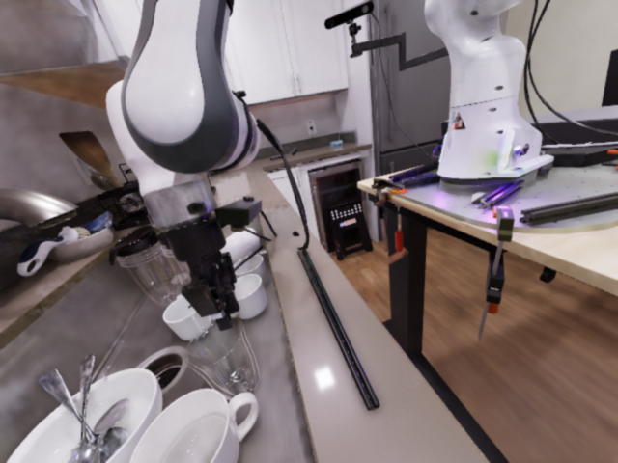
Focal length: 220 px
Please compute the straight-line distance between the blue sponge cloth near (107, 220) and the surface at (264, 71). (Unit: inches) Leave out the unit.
63.2
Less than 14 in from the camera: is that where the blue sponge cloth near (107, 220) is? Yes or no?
No.
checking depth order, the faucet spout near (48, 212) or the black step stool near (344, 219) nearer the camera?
faucet spout
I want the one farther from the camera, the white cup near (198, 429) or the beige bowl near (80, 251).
beige bowl
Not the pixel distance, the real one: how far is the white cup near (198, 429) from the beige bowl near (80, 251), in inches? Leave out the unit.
20.0
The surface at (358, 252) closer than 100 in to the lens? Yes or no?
Yes.
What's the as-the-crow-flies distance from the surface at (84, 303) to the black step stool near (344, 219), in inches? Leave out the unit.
65.1
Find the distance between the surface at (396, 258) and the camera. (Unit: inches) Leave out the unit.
30.3
